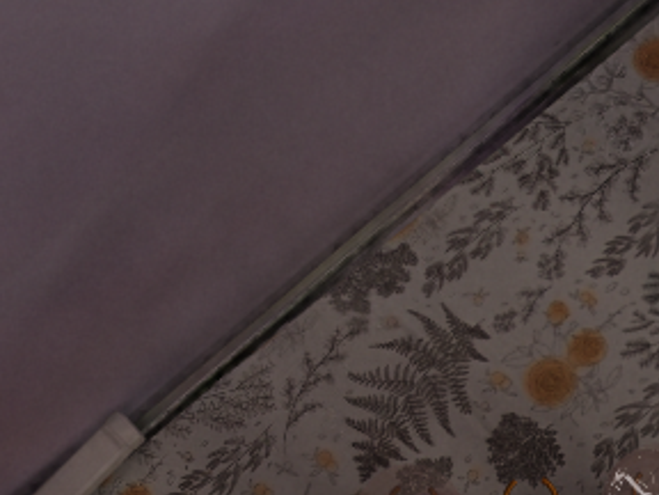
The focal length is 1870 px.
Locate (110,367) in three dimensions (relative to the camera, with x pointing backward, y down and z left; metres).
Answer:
(-1.477, 0.094, 0.171)

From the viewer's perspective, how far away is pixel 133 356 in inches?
58.71

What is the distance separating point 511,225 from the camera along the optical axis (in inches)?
61.51

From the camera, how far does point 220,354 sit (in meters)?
1.594

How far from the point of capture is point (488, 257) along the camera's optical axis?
155.8cm

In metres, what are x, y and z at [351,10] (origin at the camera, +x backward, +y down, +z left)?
(-1.264, -0.160, -0.015)

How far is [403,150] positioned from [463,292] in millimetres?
128

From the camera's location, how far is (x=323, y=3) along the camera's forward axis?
122.6cm

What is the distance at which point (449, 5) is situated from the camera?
54.06 inches

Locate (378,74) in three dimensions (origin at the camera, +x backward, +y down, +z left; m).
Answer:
(-1.383, -0.128, -0.036)

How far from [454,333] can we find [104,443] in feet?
0.988

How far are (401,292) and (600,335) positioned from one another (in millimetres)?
169

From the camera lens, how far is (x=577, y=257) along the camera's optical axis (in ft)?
5.072

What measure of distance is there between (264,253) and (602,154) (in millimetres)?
299

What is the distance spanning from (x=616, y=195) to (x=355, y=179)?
220 mm

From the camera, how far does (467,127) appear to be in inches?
63.34

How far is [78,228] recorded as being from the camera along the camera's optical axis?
1240 mm
